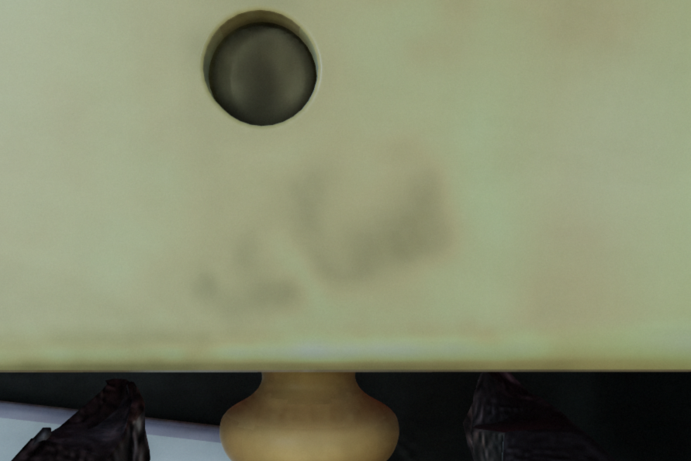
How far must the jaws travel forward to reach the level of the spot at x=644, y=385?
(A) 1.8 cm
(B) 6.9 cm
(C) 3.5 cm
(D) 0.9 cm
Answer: (C) 3.5 cm
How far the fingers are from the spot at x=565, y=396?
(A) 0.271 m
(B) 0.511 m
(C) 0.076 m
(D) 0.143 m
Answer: (C) 0.076 m
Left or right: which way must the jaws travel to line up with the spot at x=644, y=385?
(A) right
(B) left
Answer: (A) right
